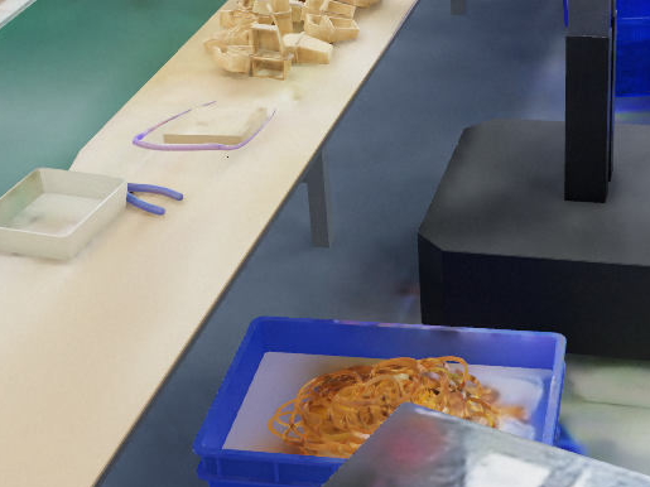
- I need to know: is the spot at pixel column 121, row 125 over 1.5 metres from the camera? Answer yes or no.
- yes
- Out of the spot at pixel column 254, row 56 and the off-white tray at column 30, row 212, which is closer in?
- The off-white tray at column 30, row 212 sits closer.
- Tell me if the blue handled pliers at column 160, row 212 is nearer to the camera than 0.82 metres. Answer yes or no.
- no
